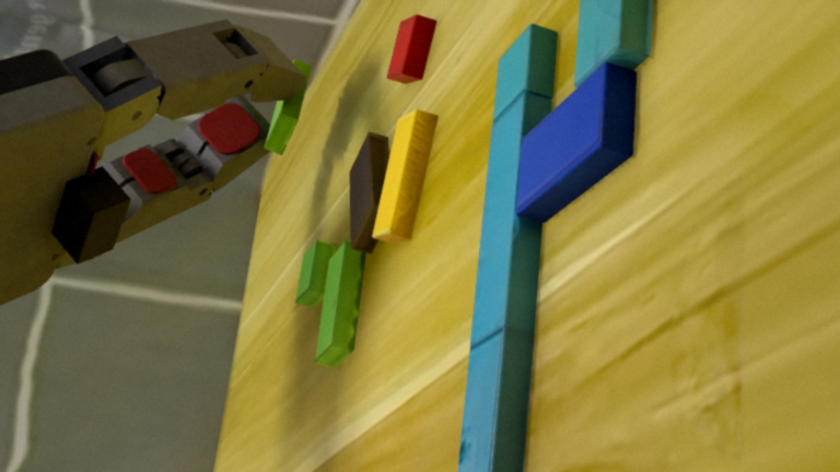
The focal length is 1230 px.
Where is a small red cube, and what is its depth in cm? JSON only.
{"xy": [405, 52], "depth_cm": 60.4}
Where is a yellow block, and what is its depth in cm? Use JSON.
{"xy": [398, 183], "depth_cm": 55.8}
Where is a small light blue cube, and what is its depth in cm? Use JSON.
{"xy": [531, 55], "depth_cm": 43.9}
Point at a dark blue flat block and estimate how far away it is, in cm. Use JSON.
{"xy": [546, 188], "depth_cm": 39.3}
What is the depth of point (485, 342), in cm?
41.0
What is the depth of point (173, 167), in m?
0.716
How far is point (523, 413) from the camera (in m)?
0.390
